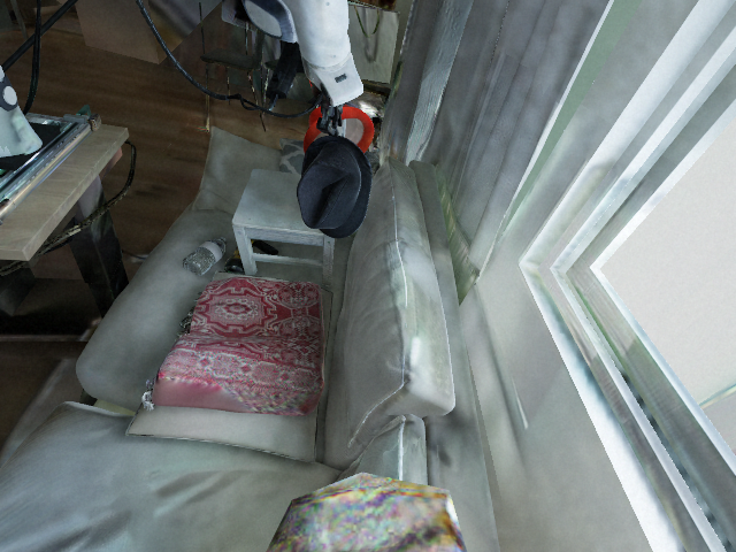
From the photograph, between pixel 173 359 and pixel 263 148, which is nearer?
pixel 173 359

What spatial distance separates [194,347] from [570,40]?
95.0cm

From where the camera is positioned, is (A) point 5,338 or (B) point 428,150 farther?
(B) point 428,150

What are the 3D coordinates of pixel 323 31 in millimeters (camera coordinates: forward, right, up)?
(525, -67, 370)

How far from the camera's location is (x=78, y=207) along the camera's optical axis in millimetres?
844

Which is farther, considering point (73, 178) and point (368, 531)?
point (73, 178)

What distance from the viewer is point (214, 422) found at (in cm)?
76.3

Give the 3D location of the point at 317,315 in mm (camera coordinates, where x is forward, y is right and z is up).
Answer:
(994, -143, -114)

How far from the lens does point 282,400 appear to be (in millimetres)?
784

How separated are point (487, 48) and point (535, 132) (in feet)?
1.915

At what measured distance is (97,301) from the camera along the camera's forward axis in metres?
1.059

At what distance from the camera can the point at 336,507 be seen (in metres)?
0.420

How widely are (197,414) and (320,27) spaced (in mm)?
779

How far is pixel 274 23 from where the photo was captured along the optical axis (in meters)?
0.539

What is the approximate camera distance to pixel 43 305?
3.906 feet

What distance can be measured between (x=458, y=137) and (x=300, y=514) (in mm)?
1292

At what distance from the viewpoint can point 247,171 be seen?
4.423 feet

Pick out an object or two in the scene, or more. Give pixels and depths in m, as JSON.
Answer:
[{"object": "clear plastic bottle", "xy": [191, 261], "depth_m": 1.061}, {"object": "red patterned folded cloth", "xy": [273, 362], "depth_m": 0.791}, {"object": "white small chair", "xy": [280, 213], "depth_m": 1.032}, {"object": "black hat", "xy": [330, 159], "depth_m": 0.803}]
